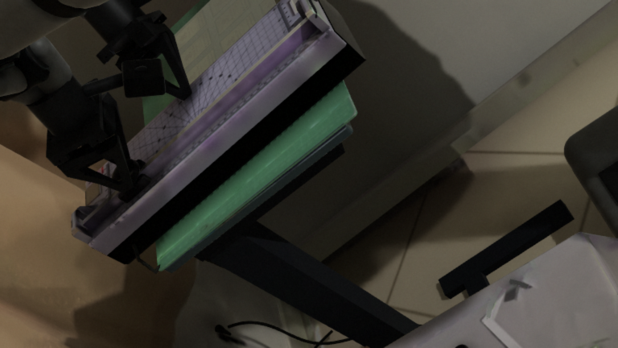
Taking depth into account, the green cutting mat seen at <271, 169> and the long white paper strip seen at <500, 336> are 32.3 cm apart.
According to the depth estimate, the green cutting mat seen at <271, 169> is 83.2 cm from the camera.
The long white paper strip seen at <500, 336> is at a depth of 85.1 cm.
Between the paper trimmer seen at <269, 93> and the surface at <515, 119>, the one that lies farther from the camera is the surface at <515, 119>.
